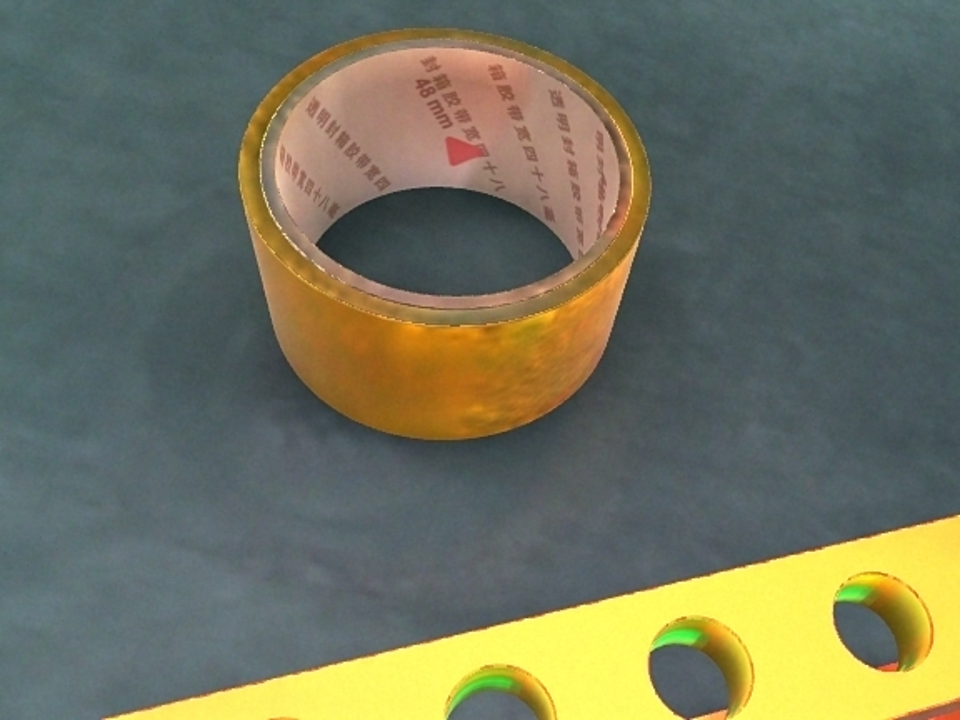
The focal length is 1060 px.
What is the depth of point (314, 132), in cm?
25.2
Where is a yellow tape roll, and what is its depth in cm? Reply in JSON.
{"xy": [590, 152], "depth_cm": 25.7}
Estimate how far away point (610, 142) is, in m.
0.24
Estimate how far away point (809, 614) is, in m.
0.13
